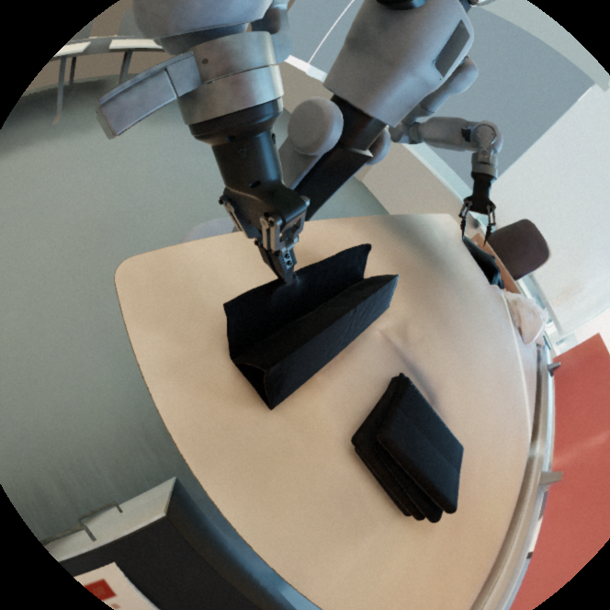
Seen from the camera, the folded black towel located at [409, 429] lies at a depth of 286 millimeters.
A straight line from the white plastic bag located at [535, 318] to the folded black towel located at [409, 429] would be 1147 millimeters long.
Looking through the camera, the white plastic bag located at [535, 318] is about 873 millimeters away.
